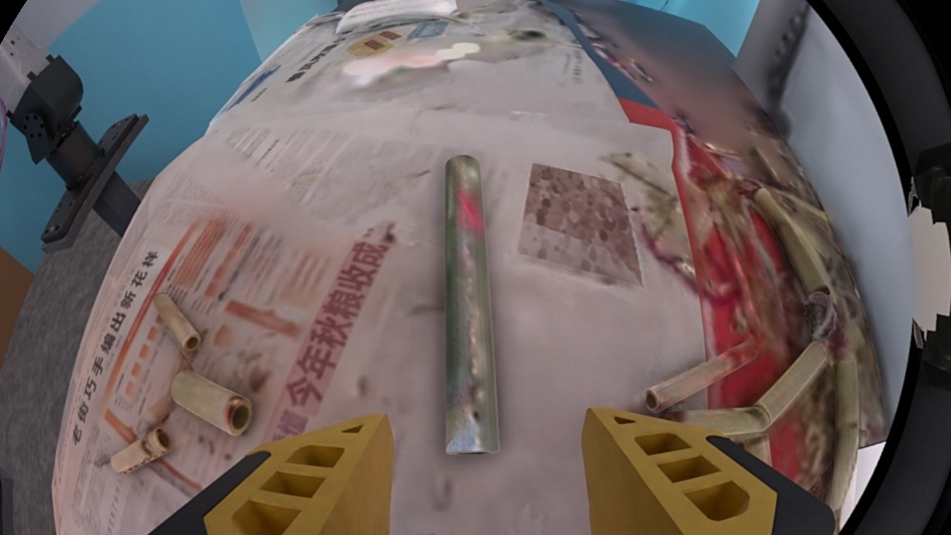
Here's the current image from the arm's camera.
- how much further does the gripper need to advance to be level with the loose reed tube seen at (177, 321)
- 0.072 meters
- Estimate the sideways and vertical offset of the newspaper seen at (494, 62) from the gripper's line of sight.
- 0.018 meters right; 0.142 meters up
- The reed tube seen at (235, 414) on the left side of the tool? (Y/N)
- Y
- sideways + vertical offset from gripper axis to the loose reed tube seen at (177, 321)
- 0.176 meters left; 0.015 meters down
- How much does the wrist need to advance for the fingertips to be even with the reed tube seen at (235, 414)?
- 0.040 meters
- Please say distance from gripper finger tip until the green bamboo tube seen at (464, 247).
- 0.099 meters
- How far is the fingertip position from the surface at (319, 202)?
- 0.187 meters
